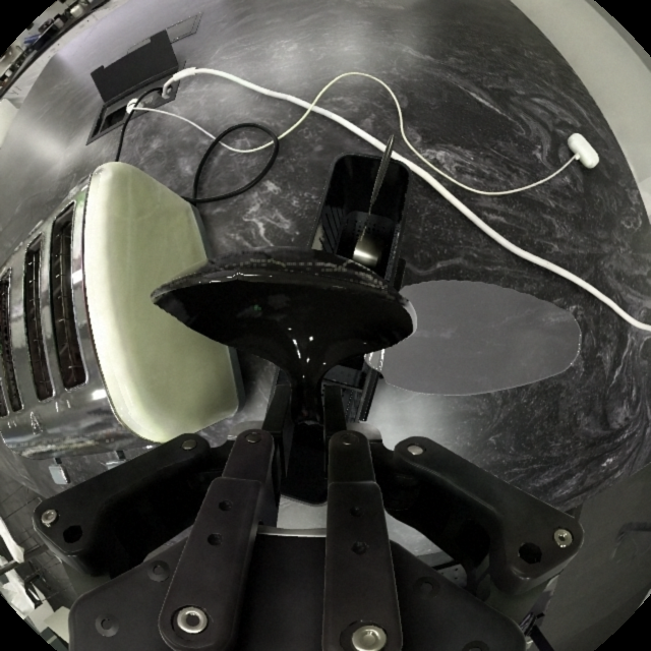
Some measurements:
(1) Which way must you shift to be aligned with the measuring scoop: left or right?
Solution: right
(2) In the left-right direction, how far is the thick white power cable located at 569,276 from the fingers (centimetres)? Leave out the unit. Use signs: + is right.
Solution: +30.0
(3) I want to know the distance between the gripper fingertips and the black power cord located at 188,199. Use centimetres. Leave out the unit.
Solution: 30.4
